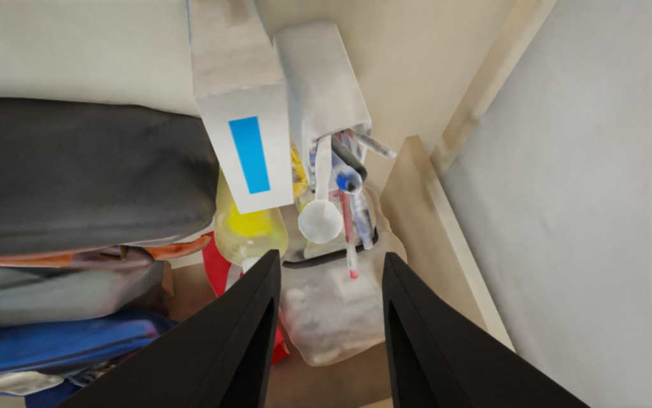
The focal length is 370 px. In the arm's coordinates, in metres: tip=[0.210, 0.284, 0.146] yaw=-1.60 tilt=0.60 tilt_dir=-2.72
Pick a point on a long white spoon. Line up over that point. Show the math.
Long white spoon: pixel (323, 220)
Going straight down, the gripper lands: above the picture
Error right in the picture ≈ 0.002 m
Error up in the picture ≈ -0.006 m
Picture right, in the arm's axes = (cos(yaw), sin(yaw)) = (cos(-1.60), sin(-1.60)) = (-0.029, -1.000)
Picture up, in the arm's axes = (-sin(yaw), cos(yaw)) = (1.000, -0.029)
Move = error right × picture right + error up × picture up = 0.002 × (-0.029, -1.000) + (-0.006) × (1.000, -0.029) = (-0.006, -0.002) m
Target = tip + move = (0.210, 0.284) + (-0.006, -0.002) = (0.204, 0.282) m
Length of the move = √((-0.006)² + (-0.002)²) = 0.006 m
Lined up to begin with (within 0.02 m)? 0.006 < 0.02, so yes
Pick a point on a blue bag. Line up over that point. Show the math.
Blue bag: pixel (16, 343)
Going straight down, the gripper lands: above the picture
Error right in the picture ≈ -0.274 m
Error up in the picture ≈ -0.244 m
Picture right, in the arm's axes = (cos(yaw), sin(yaw)) = (cos(-1.60), sin(-1.60)) = (-0.029, -1.000)
Picture up, in the arm's axes = (-sin(yaw), cos(yaw)) = (1.000, -0.029)
Move = error right × picture right + error up × picture up = -0.274 × (-0.029, -1.000) + (-0.244) × (1.000, -0.029) = (-0.236, 0.281) m
Target = tip + move = (0.210, 0.284) + (-0.236, 0.281) = (-0.026, 0.565) m
Length of the move = √((-0.236)² + 0.281²) = 0.367 m
Lined up to begin with (within 0.02 m)? 0.367 ≥ 0.02, so no
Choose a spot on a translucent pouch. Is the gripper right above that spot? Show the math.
Translucent pouch: pixel (319, 252)
Going straight down, the gripper lands: above the picture
Error right in the picture ≈ 0.019 m
Error up in the picture ≈ -0.305 m
Picture right, in the arm's axes = (cos(yaw), sin(yaw)) = (cos(-1.60), sin(-1.60)) = (-0.029, -1.000)
Picture up, in the arm's axes = (-sin(yaw), cos(yaw)) = (1.000, -0.029)
Move = error right × picture right + error up × picture up = 0.019 × (-0.029, -1.000) + (-0.305) × (1.000, -0.029) = (-0.306, -0.010) m
Target = tip + move = (0.210, 0.284) + (-0.306, -0.010) = (-0.096, 0.274) m
Length of the move = √((-0.306)² + (-0.010)²) = 0.306 m
Lined up (within 0.02 m)? 0.306 ≥ 0.02, so no
